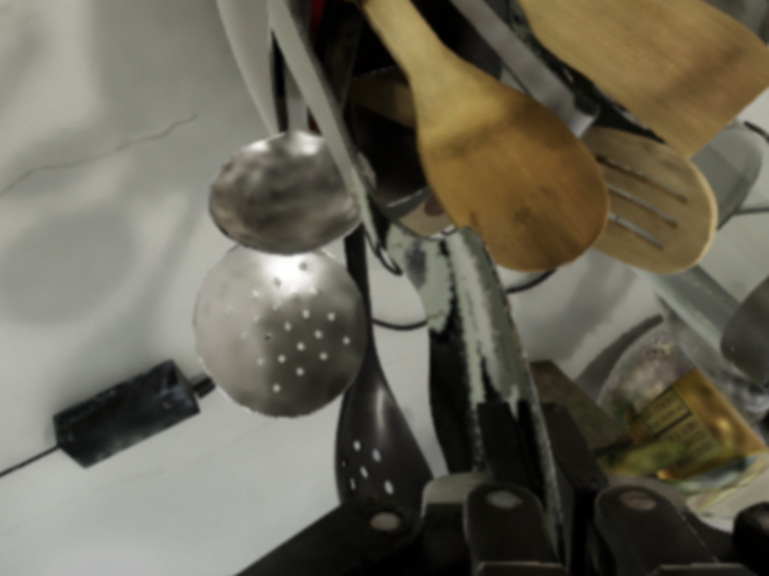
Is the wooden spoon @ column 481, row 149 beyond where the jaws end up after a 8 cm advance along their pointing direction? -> Yes.
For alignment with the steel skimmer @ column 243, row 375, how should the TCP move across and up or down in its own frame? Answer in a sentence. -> Move 9.0 cm left and 5.3 cm down.
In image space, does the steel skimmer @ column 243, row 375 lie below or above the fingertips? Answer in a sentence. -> In the photo, the steel skimmer @ column 243, row 375 is above the fingertips.
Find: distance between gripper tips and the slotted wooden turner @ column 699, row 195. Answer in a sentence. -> That's about 19.1 cm.
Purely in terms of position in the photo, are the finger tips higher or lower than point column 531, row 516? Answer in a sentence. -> The finger tips are higher in the photo.
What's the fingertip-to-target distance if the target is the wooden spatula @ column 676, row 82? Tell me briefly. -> approx 16.8 cm
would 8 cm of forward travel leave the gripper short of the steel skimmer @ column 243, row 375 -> Yes.
